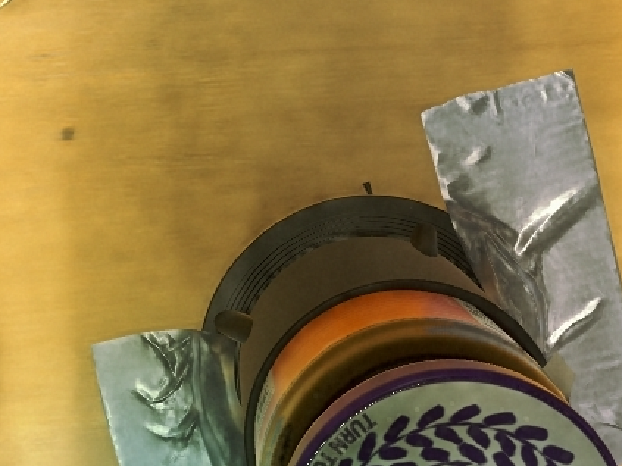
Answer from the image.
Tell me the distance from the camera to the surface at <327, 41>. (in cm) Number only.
31
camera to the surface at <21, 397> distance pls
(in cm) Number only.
32
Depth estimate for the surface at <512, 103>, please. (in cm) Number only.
32
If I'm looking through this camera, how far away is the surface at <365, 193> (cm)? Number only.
32
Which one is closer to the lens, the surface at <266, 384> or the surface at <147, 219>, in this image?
surface at <266, 384>
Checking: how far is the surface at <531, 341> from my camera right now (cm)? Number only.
26
